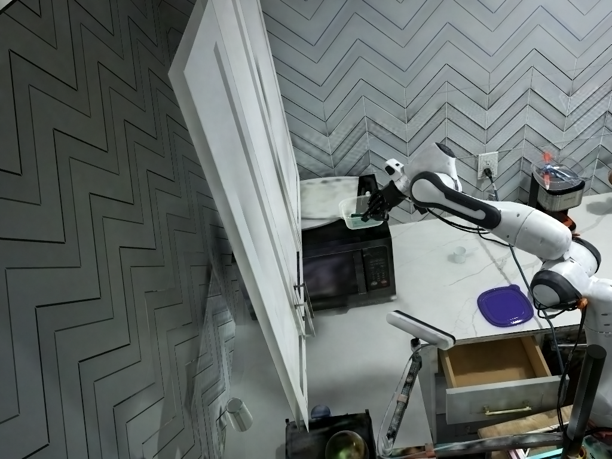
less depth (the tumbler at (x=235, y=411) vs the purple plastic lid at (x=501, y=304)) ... The tumbler.
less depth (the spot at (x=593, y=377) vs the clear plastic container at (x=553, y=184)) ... The spot at (x=593, y=377).
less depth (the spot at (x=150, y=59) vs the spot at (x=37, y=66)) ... The spot at (x=37, y=66).
